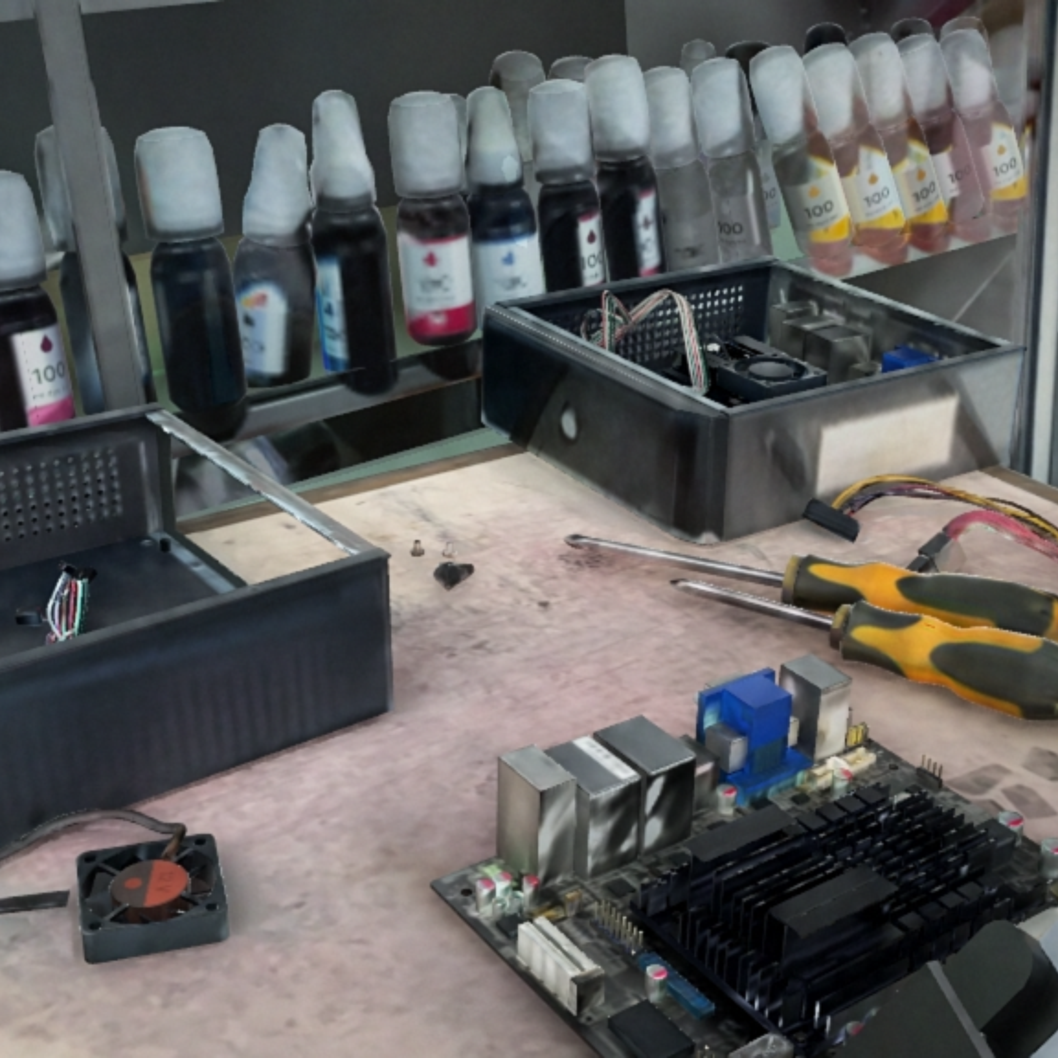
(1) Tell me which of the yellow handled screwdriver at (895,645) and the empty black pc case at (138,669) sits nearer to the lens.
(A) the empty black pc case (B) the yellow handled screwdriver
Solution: A
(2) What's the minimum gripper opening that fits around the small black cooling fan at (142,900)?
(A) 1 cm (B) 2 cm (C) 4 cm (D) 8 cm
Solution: C
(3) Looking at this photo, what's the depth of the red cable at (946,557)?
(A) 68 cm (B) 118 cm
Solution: A
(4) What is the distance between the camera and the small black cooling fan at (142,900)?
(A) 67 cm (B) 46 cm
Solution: B
